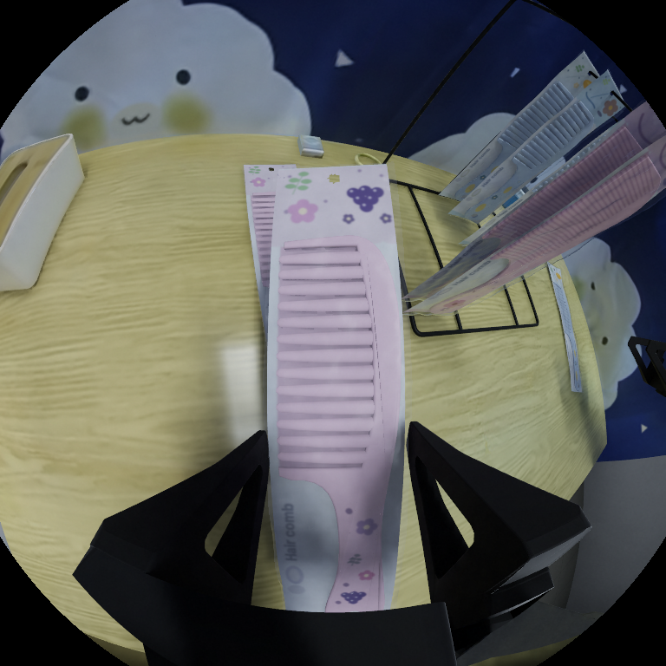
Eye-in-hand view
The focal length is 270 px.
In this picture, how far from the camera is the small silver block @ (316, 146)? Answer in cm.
27.3 centimetres

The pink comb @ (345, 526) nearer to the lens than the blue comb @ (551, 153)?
yes

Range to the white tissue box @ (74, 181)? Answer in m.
0.158 metres

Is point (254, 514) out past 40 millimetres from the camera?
yes

